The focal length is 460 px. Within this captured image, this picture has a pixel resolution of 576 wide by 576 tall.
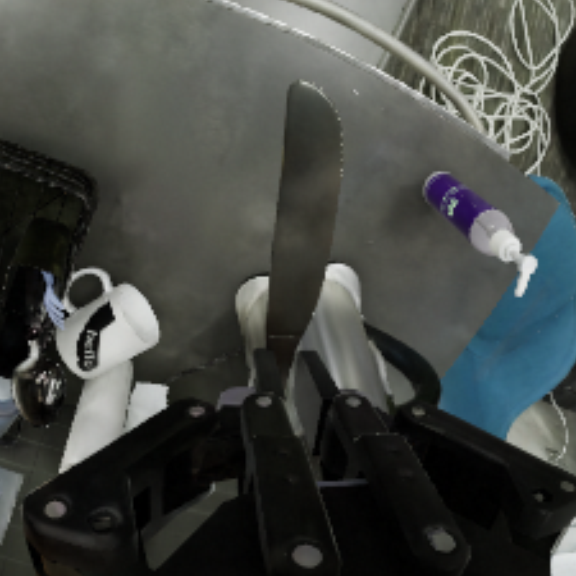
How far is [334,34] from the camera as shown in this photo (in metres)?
1.219

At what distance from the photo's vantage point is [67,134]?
45.8 cm

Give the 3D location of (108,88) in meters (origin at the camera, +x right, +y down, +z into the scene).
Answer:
(-0.186, -0.221, 0.443)

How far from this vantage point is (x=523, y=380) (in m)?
1.368

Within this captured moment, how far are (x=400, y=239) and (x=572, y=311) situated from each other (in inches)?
44.00

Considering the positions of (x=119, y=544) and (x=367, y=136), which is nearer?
(x=119, y=544)

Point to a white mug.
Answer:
(88, 346)

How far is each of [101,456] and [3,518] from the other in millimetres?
527

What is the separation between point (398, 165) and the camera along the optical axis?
0.547 metres

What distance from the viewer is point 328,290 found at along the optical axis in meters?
0.564

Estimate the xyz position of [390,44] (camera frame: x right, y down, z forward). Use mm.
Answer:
(147, -317, 547)

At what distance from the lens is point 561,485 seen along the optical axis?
0.302 ft

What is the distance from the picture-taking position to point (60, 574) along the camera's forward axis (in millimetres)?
69

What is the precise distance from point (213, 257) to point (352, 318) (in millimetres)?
186

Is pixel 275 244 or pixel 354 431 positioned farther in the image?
pixel 275 244

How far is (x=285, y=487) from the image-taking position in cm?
8.2

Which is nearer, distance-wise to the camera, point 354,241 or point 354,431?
point 354,431

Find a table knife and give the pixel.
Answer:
(303, 280)

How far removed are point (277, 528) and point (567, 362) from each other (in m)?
1.576
